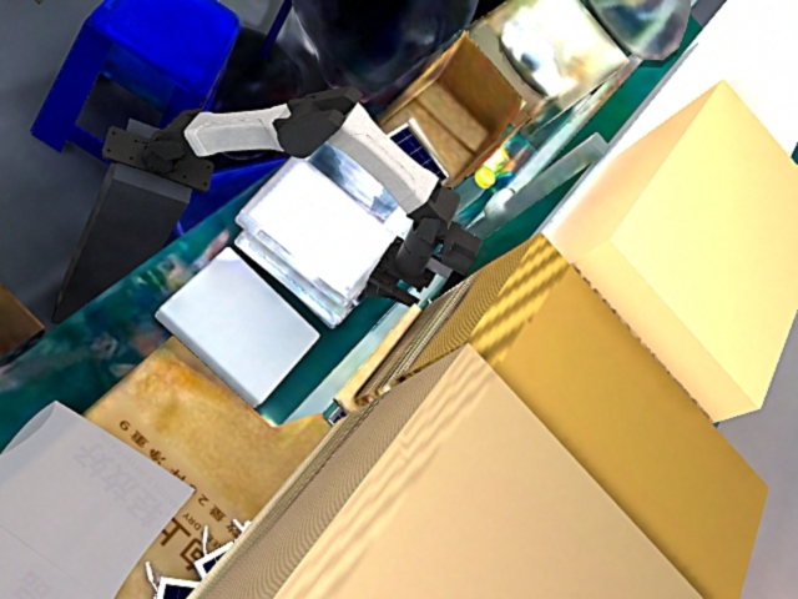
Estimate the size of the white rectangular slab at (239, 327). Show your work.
Physical size ≈ 23.7 cm
Endpoints: (189, 279), (287, 374)
Size in pixels = √((287 − 189)² + (374 − 279)²) = 136 px
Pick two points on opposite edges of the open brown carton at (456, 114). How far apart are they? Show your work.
Physical size ≈ 25.0 cm
Endpoints: (419, 75), (494, 153)
Size in pixels = √((494 − 419)² + (153 − 75)²) = 108 px
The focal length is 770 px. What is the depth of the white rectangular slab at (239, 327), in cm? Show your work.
Depth = focal length × physical size ÷ size in pixels = 770 × 23.7 ÷ 136 = 134.2 cm
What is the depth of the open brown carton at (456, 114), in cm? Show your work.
Depth = focal length × physical size ÷ size in pixels = 770 × 25.0 ÷ 108 = 178.2 cm
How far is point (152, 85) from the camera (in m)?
1.841
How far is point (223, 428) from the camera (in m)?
1.296
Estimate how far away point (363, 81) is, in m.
1.974
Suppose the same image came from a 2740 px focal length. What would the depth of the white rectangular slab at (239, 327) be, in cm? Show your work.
Depth = focal length × physical size ÷ size in pixels = 2740 × 23.7 ÷ 136 = 477.5 cm
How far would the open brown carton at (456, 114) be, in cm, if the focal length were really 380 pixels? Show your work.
Depth = focal length × physical size ÷ size in pixels = 380 × 25.0 ÷ 108 = 88.0 cm
